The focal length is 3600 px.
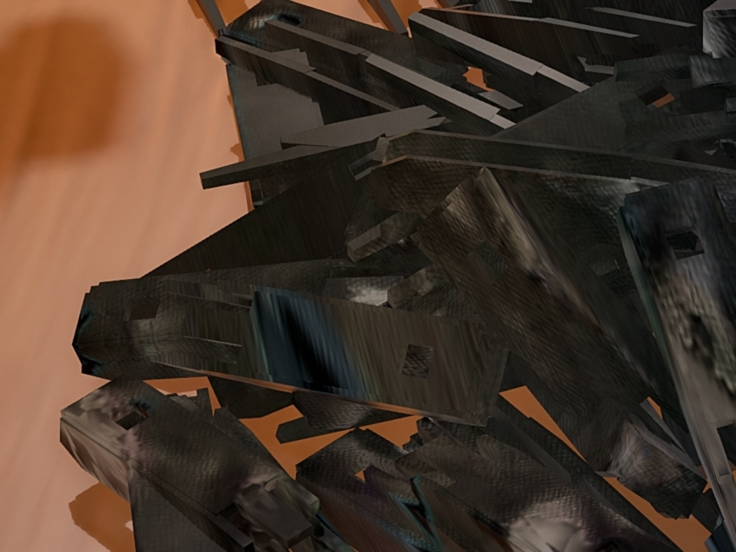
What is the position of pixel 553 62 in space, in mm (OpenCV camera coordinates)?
(27, -31, 521)

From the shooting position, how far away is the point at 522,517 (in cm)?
46.1

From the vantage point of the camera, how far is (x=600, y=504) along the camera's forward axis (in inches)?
18.16

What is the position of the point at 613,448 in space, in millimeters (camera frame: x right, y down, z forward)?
(32, 22, 466)

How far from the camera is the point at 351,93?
54.6 centimetres

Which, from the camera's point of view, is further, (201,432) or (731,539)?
(201,432)

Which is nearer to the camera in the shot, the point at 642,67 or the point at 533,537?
the point at 533,537

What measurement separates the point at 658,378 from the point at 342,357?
0.044 m

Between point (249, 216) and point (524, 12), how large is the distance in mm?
56

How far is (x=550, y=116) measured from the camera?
498mm

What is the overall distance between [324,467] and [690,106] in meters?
0.071

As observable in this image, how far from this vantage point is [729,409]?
45.1 cm

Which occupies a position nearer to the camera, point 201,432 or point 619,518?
point 619,518

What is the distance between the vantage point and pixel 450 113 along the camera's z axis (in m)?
0.512

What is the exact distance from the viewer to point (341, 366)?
48.7cm

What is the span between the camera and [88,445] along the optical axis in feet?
1.635

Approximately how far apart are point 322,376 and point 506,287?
1.16 inches

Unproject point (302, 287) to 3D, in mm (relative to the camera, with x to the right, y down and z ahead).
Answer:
(-9, 2, 506)

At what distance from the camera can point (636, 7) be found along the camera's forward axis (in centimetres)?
52.9

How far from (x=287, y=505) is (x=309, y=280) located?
0.038 meters

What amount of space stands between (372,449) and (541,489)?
3.7 centimetres
